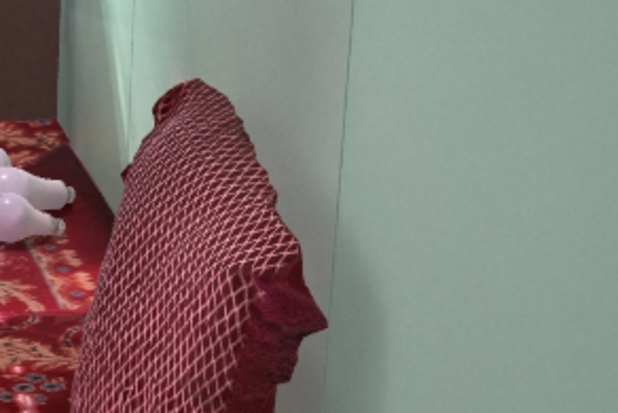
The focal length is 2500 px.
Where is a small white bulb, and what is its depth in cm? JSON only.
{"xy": [24, 223], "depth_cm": 315.0}
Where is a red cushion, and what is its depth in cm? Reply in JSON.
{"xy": [195, 308], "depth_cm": 222.2}
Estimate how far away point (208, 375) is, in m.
2.194
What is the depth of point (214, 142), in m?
2.374
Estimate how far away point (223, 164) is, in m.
2.326
